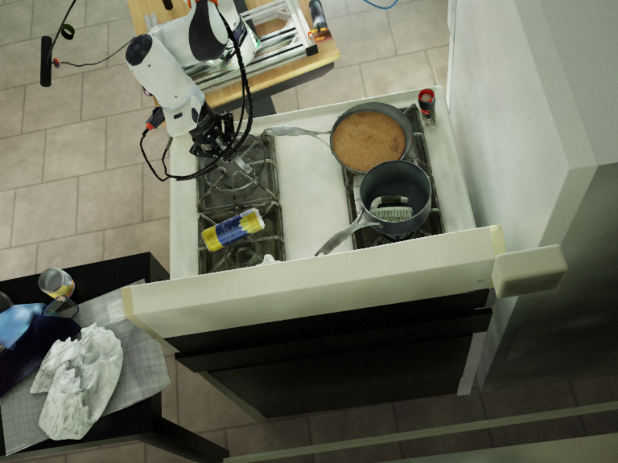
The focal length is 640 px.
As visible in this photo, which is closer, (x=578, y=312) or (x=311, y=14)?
(x=578, y=312)

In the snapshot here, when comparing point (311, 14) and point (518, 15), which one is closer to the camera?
point (518, 15)

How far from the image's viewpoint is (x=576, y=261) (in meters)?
1.162

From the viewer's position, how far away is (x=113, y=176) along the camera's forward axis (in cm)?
287.7

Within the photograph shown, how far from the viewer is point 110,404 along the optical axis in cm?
164.0

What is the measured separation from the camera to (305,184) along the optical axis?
5.373 feet

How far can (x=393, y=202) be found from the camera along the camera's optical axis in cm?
152.6

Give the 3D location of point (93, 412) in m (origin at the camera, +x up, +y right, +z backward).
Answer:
(-0.460, -0.546, -1.611)

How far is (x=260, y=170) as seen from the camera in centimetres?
151.0

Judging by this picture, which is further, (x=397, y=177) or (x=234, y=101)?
(x=234, y=101)

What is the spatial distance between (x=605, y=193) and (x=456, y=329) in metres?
0.681

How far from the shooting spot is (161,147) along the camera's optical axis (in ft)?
9.525

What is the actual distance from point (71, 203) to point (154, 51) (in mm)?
1787

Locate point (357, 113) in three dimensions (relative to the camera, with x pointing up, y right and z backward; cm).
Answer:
(30.0, 12.4, -162.0)

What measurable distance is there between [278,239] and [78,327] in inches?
23.95

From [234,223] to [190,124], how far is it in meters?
0.291

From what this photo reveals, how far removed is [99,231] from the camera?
2.763 meters
